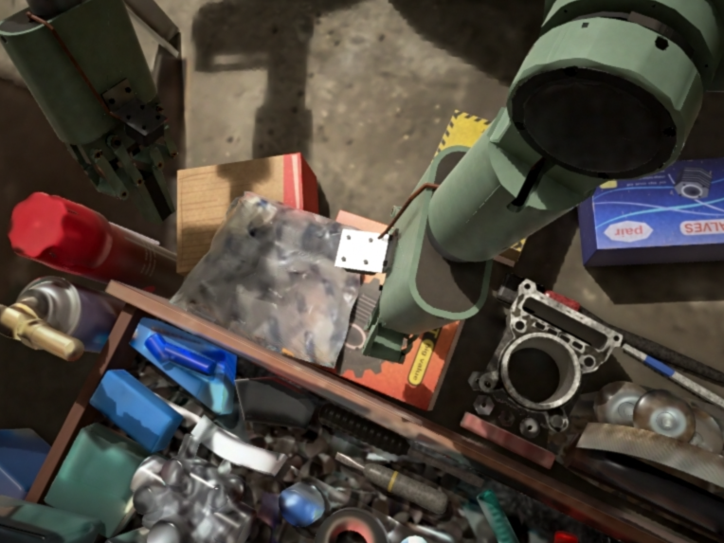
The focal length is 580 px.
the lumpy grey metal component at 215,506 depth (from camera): 504 mm.
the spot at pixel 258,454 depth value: 554 mm.
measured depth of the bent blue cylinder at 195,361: 567 mm.
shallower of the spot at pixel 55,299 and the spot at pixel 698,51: The spot at pixel 698,51.
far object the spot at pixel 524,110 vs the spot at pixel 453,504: The spot at pixel 453,504.
